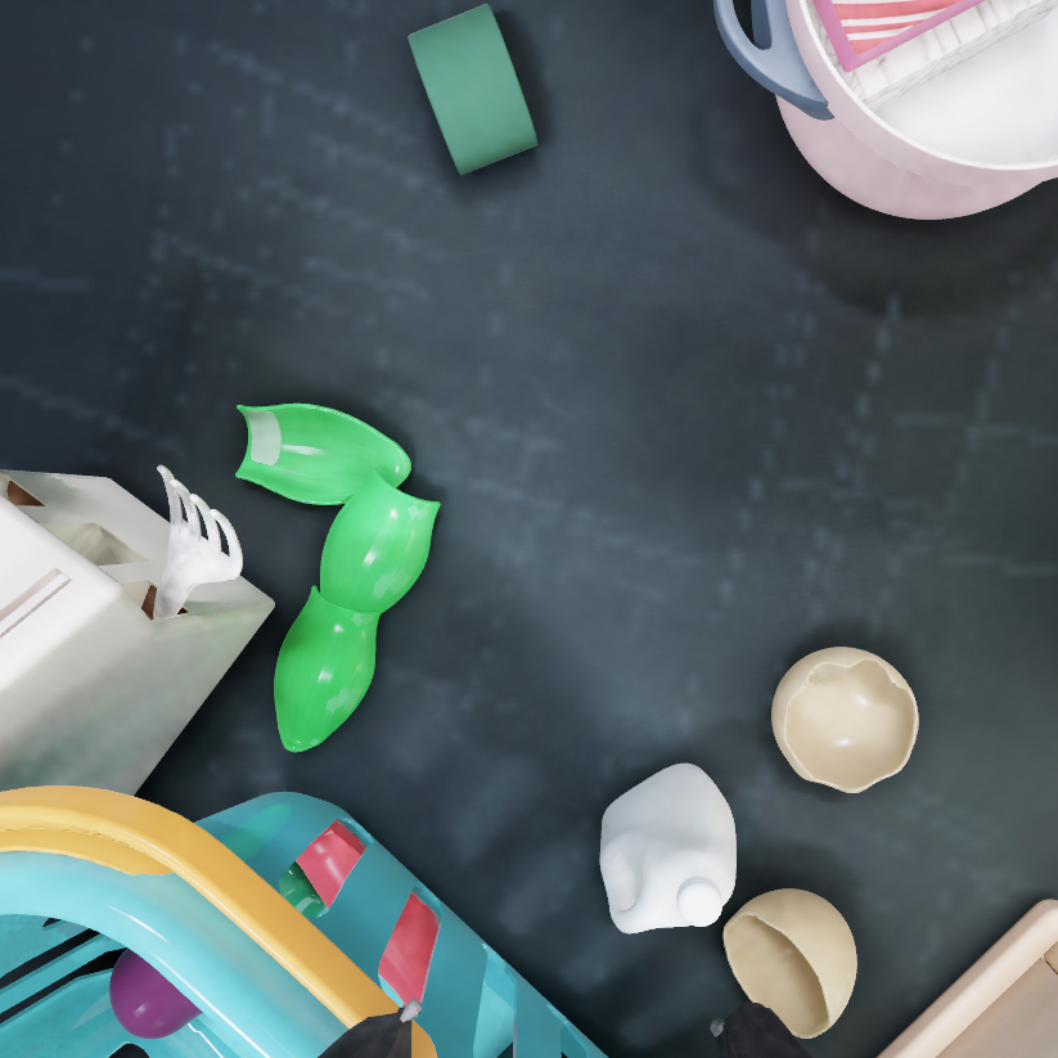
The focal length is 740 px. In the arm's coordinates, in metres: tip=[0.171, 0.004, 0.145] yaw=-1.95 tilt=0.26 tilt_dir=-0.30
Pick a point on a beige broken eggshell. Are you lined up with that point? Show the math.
Beige broken eggshell: at (867, 717)
Going straight down, the gripper lands at: (601, 680)
Gap right in the picture ≈ 0.091 m
Gap up in the picture ≈ -0.012 m
Picture right, in the arm's axes = (cos(yaw), sin(yaw)) = (cos(-1.95), sin(-1.95)) = (-0.370, -0.929)
Picture up, in the arm's axes = (-sin(yaw), cos(yaw)) = (0.929, -0.370)
Move = gap right · picture right + gap up · picture up = 0.091 · (-0.370, -0.929) + (-0.012) · (0.929, -0.370) = (-0.045, -0.080) m
Target = tip + move = (0.171, 0.004) + (-0.045, -0.080) = (0.126, -0.076) m
Length of the move = √((-0.045)² + (-0.080)²) = 0.092 m
Lined up (within 0.02 m)? 0.092 ≥ 0.02, so no
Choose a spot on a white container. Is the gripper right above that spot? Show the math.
White container: at (687, 863)
Going straight down, the gripper lands at: (601, 680)
Gap right in the picture ≈ 0.025 m
Gap up in the picture ≈ -0.035 m
Picture right, in the arm's axes = (cos(yaw), sin(yaw)) = (cos(-1.95), sin(-1.95)) = (-0.370, -0.929)
Picture up, in the arm's axes = (-sin(yaw), cos(yaw)) = (0.929, -0.370)
Move = gap right · picture right + gap up · picture up = 0.025 · (-0.370, -0.929) + (-0.035) · (0.929, -0.370) = (-0.042, -0.010) m
Target = tip + move = (0.171, 0.004) + (-0.042, -0.010) = (0.129, -0.006) m
Length of the move = √((-0.042)² + (-0.010)²) = 0.043 m
Lined up (within 0.02 m)? 0.043 ≥ 0.02, so no
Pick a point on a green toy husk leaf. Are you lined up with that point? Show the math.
Green toy husk leaf: at (313, 697)
Going straight down, the gripper lands at: (601, 680)
Gap right in the picture ≈ -0.097 m
Gap up in the picture ≈ -0.004 m
Picture right, in the arm's axes = (cos(yaw), sin(yaw)) = (cos(-1.95), sin(-1.95)) = (-0.370, -0.929)
Picture up, in the arm's axes = (-sin(yaw), cos(yaw)) = (0.929, -0.370)
Move = gap right · picture right + gap up · picture up = -0.097 · (-0.370, -0.929) + (-0.004) · (0.929, -0.370) = (0.032, 0.092) m
Target = tip + move = (0.171, 0.004) + (0.032, 0.092) = (0.203, 0.096) m
Length of the move = √(0.032² + 0.092²) = 0.097 m
Lined up (within 0.02 m)? 0.097 ≥ 0.02, so no
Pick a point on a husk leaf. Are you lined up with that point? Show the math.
Husk leaf: at (315, 454)
Going straight down, the gripper lands at: (601, 680)
Gap right in the picture ≈ -0.097 m
Gap up in the picture ≈ 0.079 m
Picture right, in the arm's axes = (cos(yaw), sin(yaw)) = (cos(-1.95), sin(-1.95)) = (-0.370, -0.929)
Picture up, in the arm's axes = (-sin(yaw), cos(yaw)) = (0.929, -0.370)
Move = gap right · picture right + gap up · picture up = -0.097 · (-0.370, -0.929) + 0.079 · (0.929, -0.370) = (0.109, 0.061) m
Target = tip + move = (0.171, 0.004) + (0.109, 0.061) = (0.280, 0.065) m
Length of the move = √(0.109² + 0.061²) = 0.125 m
Lined up (within 0.02 m)? 0.125 ≥ 0.02, so no
